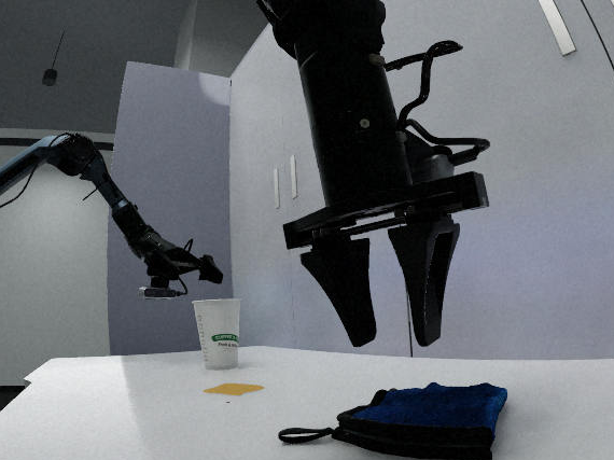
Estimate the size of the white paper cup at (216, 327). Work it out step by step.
Actual size ≈ 11.8 cm
Edges: (216, 299), (216, 370)
Apparent size = 370 − 299 = 71 px
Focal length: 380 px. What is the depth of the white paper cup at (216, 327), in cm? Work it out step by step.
Distance from the camera = focal length × actual size ÷ apparent size = 380 × 11.8 ÷ 71 = 63.2 cm
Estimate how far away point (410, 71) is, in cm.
62.1
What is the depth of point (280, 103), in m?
1.053
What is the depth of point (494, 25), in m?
0.465
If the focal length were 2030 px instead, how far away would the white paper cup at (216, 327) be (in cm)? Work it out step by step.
Distance from the camera = focal length × actual size ÷ apparent size = 2030 × 11.8 ÷ 71 = 337.4 cm
